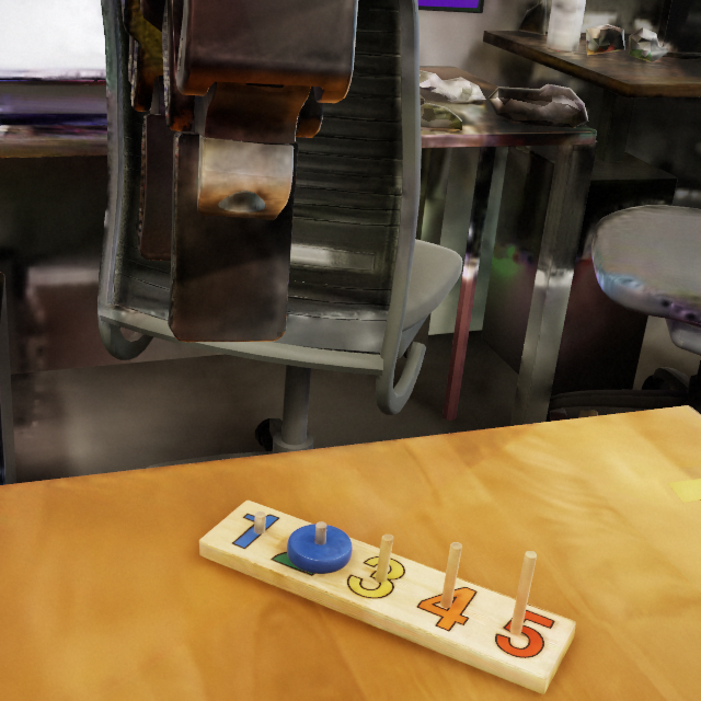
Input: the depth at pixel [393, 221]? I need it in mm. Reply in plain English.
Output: The camera sees pixel [393, 221] at a depth of 1532 mm.
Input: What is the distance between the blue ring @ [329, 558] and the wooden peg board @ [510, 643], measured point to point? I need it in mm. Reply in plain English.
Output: As the crow flies, the blue ring @ [329, 558] to the wooden peg board @ [510, 643] is 112 mm.
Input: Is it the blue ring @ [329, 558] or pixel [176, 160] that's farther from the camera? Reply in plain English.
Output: Checking the blue ring @ [329, 558] against pixel [176, 160], the farther from the camera turns out to be the blue ring @ [329, 558].
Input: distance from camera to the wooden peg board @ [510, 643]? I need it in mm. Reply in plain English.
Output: The wooden peg board @ [510, 643] has a depth from the camera of 572 mm.
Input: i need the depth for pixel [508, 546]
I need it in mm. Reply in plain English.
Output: The depth of pixel [508, 546] is 675 mm.
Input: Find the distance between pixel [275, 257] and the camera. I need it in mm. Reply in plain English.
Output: Pixel [275, 257] appears at a camera distance of 200 mm.
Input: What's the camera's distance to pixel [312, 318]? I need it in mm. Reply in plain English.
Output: The camera sees pixel [312, 318] at a depth of 1574 mm.
